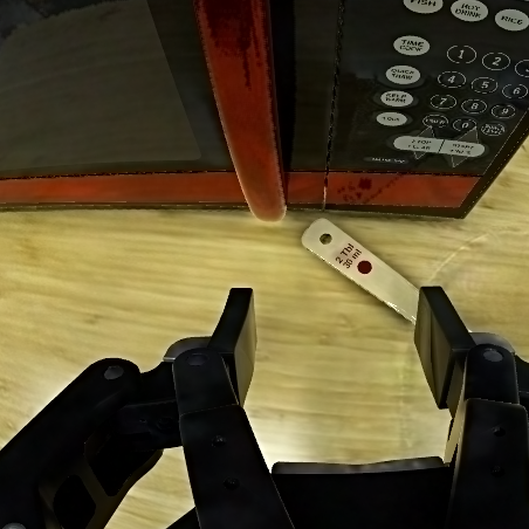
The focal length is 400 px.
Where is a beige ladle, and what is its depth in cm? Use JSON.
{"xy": [393, 290], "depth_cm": 26.7}
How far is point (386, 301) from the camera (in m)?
0.265
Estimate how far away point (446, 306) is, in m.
0.111
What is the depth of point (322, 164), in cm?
21.6
